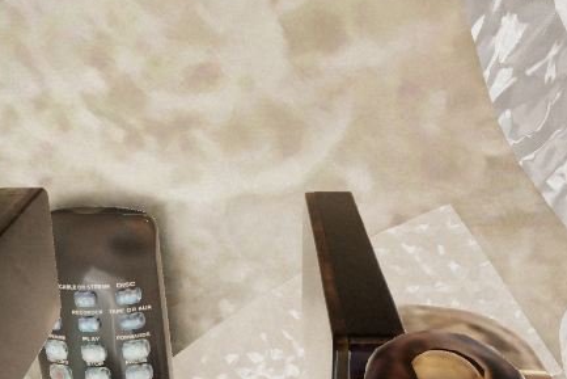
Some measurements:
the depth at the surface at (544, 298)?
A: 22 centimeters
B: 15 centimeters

A

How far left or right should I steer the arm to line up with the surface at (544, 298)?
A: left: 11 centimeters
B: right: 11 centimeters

B

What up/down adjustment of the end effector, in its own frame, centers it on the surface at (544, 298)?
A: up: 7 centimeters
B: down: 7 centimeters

B

